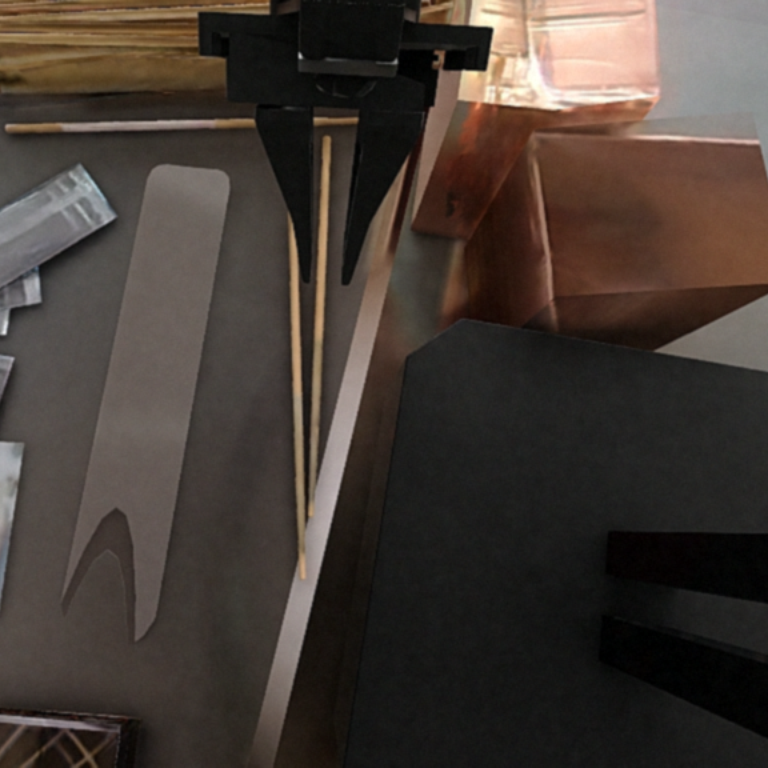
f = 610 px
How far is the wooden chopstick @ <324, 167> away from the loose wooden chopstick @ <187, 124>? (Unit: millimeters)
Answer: 94 mm
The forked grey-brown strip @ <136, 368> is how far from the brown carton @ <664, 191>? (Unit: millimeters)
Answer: 686 mm
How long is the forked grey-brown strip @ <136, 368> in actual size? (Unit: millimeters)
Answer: 242 mm
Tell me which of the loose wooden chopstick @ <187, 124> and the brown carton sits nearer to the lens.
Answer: the loose wooden chopstick
